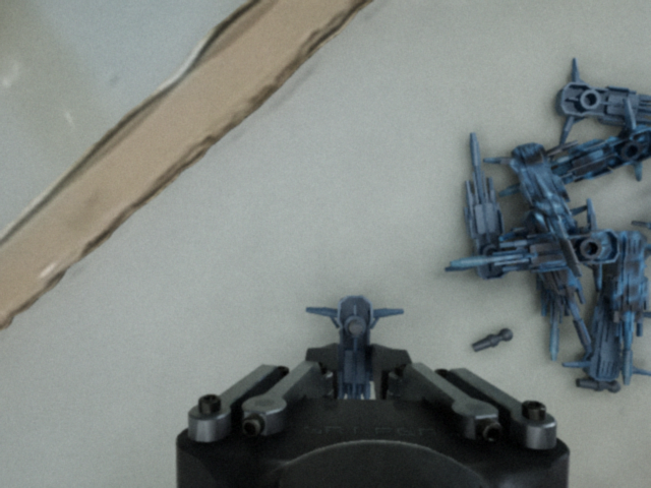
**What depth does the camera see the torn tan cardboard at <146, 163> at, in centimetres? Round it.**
~27 cm

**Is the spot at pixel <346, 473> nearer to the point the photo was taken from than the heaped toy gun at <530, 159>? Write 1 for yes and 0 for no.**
1

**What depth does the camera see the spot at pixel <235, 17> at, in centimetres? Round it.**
~26 cm

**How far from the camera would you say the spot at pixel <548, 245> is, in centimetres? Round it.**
~23 cm

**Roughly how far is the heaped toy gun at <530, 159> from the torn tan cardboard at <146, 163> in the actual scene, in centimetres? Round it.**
~21 cm

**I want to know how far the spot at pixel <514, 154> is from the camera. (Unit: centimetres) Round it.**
~25 cm

